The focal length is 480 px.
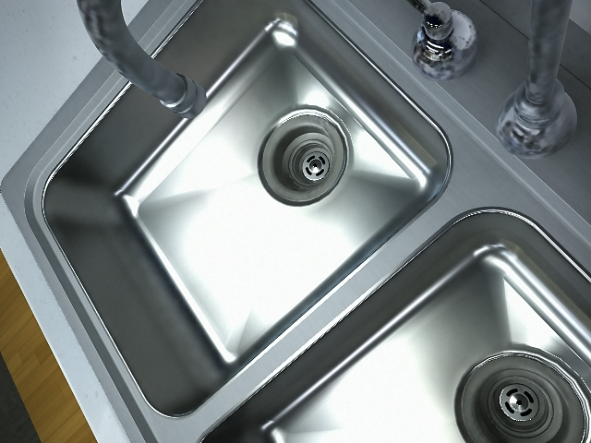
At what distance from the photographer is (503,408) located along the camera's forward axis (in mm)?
548

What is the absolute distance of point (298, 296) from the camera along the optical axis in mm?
601

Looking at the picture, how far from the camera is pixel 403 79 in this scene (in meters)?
0.452

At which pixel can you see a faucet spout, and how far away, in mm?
(105, 17), 199 mm

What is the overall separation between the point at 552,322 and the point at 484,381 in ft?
0.312

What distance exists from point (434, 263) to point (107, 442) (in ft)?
1.352

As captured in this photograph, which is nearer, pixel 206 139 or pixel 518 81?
pixel 518 81

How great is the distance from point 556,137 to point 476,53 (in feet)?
0.334

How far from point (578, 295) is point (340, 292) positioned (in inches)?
8.90

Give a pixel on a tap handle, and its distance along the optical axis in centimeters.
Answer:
(432, 17), 37.1 centimeters

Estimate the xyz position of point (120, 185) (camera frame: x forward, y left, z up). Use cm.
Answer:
(71.1, 25.8, 5.4)

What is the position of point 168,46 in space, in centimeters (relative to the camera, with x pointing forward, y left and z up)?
(58.1, 15.3, 21.0)

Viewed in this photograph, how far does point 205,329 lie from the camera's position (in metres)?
0.649

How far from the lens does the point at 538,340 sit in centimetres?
49.4

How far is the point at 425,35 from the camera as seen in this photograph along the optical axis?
400mm

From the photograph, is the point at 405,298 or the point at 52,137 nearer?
the point at 405,298

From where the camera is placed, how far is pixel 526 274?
498 millimetres

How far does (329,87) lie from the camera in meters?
0.615

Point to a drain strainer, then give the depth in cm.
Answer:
(518, 401), 54.1 cm

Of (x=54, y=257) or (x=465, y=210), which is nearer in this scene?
(x=465, y=210)
